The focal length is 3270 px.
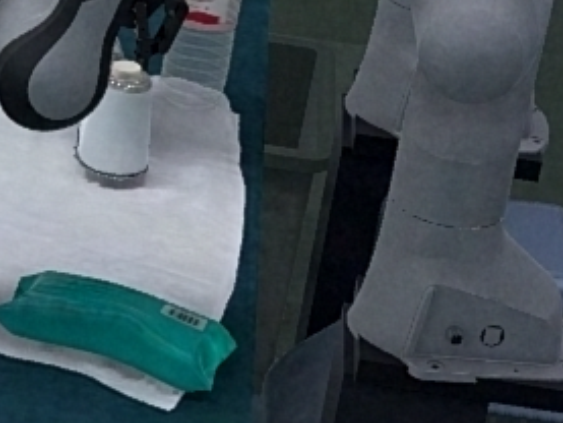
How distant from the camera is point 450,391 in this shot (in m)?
3.055

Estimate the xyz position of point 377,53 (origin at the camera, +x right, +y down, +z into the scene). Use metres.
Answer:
(0.102, -0.169, 3.510)

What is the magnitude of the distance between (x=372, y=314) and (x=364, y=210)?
19.03 inches

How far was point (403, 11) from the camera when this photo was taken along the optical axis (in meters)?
3.471

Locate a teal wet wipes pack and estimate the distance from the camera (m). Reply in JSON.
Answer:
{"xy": [55, 306], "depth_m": 2.975}

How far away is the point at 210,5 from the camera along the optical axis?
344.4cm

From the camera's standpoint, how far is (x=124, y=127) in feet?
10.812

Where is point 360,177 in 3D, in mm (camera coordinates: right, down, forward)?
(85, -36, 3530)

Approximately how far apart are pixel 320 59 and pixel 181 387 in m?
1.751

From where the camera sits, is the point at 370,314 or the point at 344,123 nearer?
the point at 370,314

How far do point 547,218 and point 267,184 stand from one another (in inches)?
41.16

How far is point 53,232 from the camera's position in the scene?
320.1 cm

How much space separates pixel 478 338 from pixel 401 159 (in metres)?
0.185

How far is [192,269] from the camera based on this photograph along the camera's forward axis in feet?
10.430

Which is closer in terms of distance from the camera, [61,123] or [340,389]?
[61,123]

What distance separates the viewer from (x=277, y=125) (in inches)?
186.95

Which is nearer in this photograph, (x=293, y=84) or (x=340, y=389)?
(x=340, y=389)

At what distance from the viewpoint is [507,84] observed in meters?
2.879
